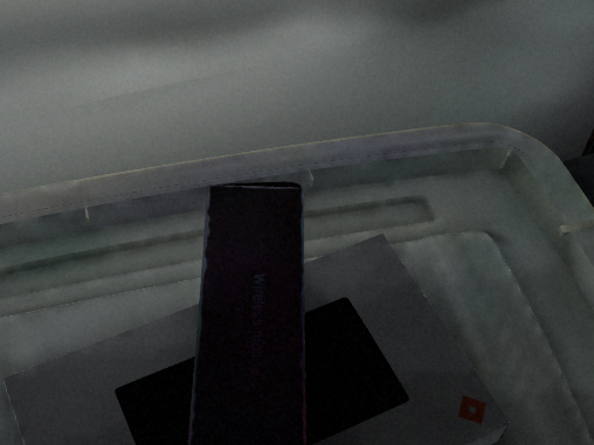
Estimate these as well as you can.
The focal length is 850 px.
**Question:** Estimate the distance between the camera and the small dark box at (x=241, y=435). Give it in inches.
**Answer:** The camera is 10.1 inches from the small dark box at (x=241, y=435).

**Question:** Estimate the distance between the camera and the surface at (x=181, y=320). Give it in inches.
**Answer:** The camera is 13.9 inches from the surface at (x=181, y=320).

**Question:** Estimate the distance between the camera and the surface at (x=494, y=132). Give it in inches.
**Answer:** The camera is 17.9 inches from the surface at (x=494, y=132).

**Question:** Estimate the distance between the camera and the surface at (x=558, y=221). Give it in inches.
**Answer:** The camera is 16.8 inches from the surface at (x=558, y=221).

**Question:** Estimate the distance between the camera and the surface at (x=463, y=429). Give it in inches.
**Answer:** The camera is 13.0 inches from the surface at (x=463, y=429).

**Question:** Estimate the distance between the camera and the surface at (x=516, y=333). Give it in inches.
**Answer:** The camera is 15.3 inches from the surface at (x=516, y=333).

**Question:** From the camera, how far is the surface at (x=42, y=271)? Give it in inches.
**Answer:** 15.8 inches, roughly.

